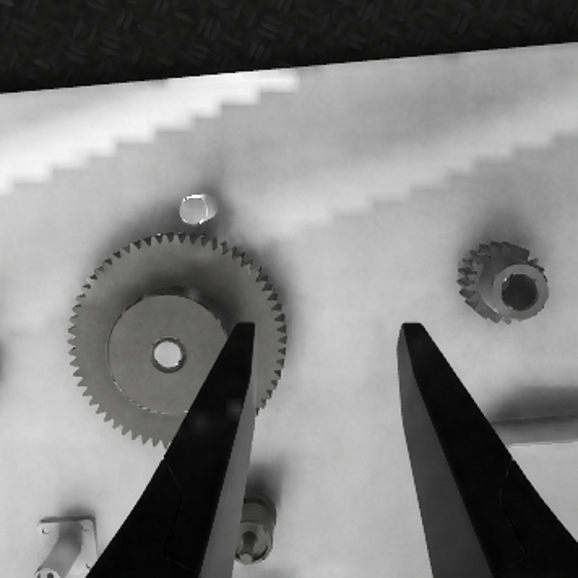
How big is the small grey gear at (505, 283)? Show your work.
True span ≈ 2.7 cm
Opposite edges: (463, 262), (545, 303)
Span in the image = sqrt((545 - 463)^2 + (303 - 262)^2) = 92 px
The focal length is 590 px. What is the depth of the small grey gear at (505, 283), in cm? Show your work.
Depth = focal length * true span / span in the image = 590 * 2.7 / 92 = 17.3 cm
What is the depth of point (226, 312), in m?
0.168
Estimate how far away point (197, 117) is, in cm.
17.3
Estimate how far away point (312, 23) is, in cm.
17.7
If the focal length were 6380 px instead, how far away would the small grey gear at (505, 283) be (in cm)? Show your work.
Depth = focal length * true span / span in the image = 6380 * 2.7 / 92 = 187.2 cm
